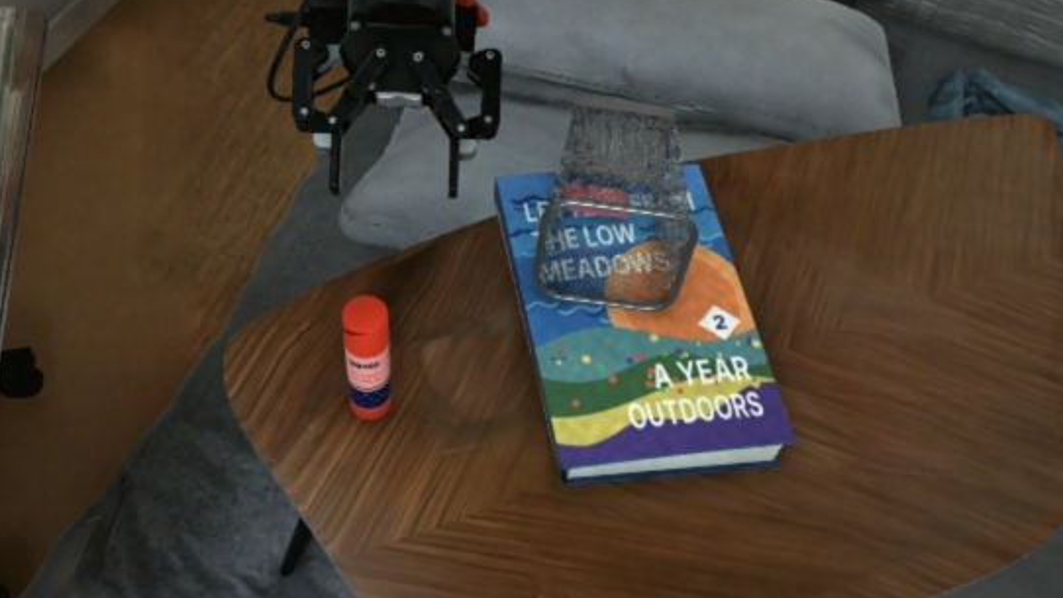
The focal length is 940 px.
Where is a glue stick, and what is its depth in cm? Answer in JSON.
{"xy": [367, 379], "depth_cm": 59.7}
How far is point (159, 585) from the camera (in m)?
1.006
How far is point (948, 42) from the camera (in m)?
1.798
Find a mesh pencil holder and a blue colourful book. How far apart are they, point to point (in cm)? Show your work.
Mesh pencil holder: at (648, 126), depth: about 69.3 cm
Blue colourful book: at (685, 359), depth: about 65.1 cm
Gap in the image plane: about 16.7 cm
Depth gap = 69.3 - 65.1 = 4.2 cm
Total distance = sqrt(gap in the image plane^2 + depth gap^2) = sqrt(16.7^2 + 4.2^2) = 17.2 cm
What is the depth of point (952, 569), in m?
0.619
